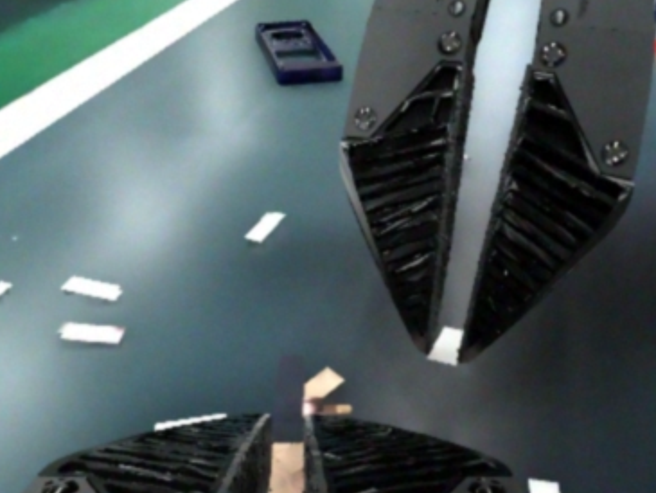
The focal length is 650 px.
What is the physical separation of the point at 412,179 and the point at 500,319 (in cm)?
3.8

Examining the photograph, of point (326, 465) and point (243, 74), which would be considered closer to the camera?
point (326, 465)

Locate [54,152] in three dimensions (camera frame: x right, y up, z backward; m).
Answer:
(-0.143, 0.049, -0.337)

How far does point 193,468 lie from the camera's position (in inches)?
3.51

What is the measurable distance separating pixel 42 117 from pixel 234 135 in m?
0.115

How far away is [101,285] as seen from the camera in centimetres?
24.5

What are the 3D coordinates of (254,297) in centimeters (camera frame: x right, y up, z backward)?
(-2.8, -1.9, -24.4)

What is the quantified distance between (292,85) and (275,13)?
162mm

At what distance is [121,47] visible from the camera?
47.0 centimetres

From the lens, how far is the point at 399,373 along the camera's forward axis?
0.701ft

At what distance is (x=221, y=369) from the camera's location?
0.700 ft

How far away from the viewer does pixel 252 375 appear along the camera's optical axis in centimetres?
21.2

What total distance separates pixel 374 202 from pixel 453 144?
0.073ft

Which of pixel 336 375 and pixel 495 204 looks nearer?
pixel 495 204

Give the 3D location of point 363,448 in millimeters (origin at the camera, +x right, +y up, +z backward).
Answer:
(5, -31, -100)

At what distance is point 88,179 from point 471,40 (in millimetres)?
221

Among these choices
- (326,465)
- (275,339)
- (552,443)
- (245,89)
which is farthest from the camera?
(245,89)

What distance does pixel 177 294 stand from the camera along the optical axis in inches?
9.62

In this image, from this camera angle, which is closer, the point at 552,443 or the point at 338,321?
the point at 552,443

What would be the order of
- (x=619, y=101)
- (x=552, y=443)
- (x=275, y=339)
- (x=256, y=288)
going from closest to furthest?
(x=619, y=101), (x=552, y=443), (x=275, y=339), (x=256, y=288)

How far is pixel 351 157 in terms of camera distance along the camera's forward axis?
15.5 cm

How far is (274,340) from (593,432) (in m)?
0.104

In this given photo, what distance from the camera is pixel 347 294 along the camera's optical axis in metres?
0.246
